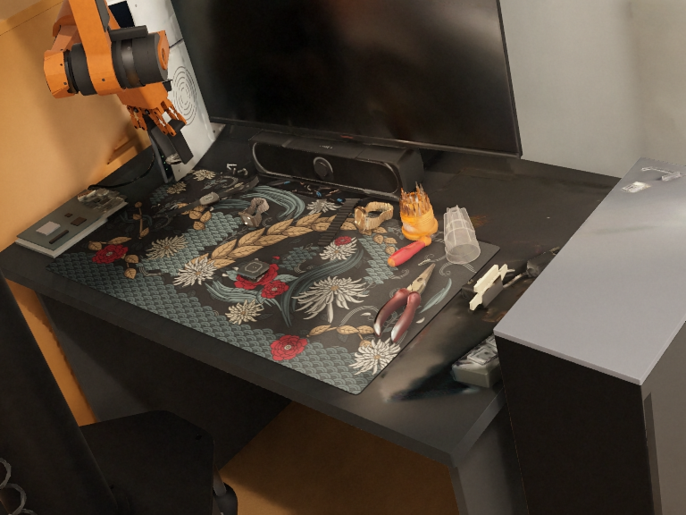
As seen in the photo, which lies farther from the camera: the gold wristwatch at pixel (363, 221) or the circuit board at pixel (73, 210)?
the circuit board

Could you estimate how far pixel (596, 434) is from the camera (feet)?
~3.9 feet

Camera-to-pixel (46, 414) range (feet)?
~5.3 feet

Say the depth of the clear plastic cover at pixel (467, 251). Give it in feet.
~5.1 feet

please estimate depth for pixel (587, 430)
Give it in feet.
~3.9 feet

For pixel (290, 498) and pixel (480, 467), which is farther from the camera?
pixel (290, 498)

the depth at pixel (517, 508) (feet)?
~4.9 feet

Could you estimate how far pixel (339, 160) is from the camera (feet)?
~5.8 feet

